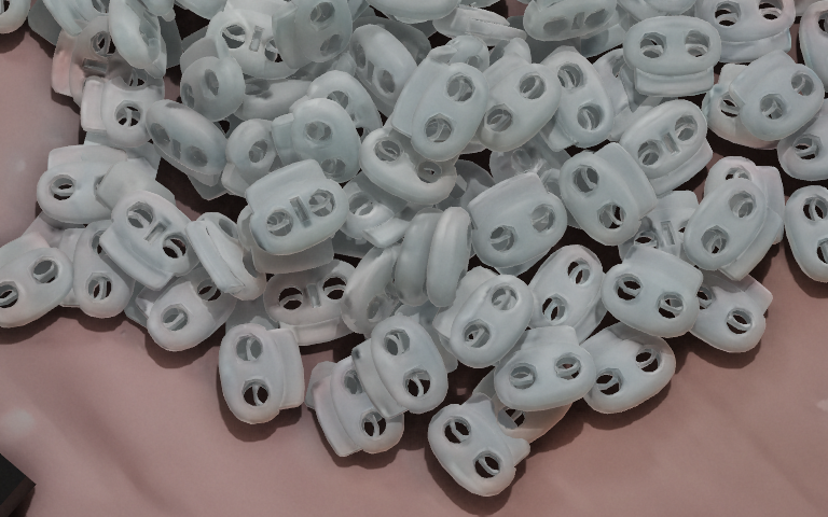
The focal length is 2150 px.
### gripper aperture needed for the cord lock at x=376, y=369?
18mm

### What's the z-distance of the cord lock at x=376, y=369 from the camera?
465mm

